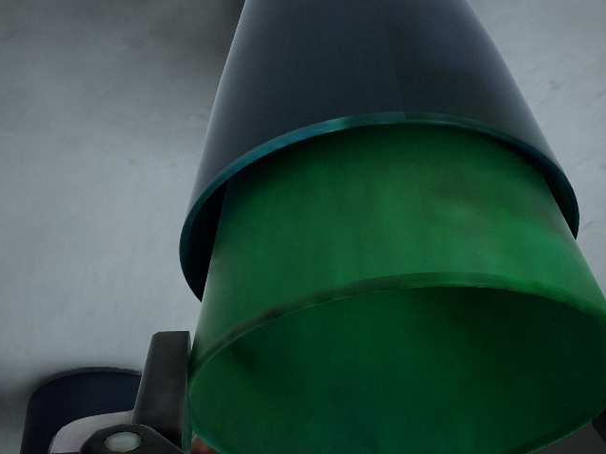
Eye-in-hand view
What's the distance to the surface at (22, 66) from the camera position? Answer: 235 mm
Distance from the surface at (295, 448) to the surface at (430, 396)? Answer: 33 mm
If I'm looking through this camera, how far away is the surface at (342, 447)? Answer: 189 mm
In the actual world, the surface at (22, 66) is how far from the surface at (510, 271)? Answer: 159 mm
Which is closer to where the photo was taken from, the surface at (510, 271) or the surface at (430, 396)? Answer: the surface at (510, 271)
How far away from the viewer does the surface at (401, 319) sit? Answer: 203 mm
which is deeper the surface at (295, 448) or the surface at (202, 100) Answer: the surface at (202, 100)
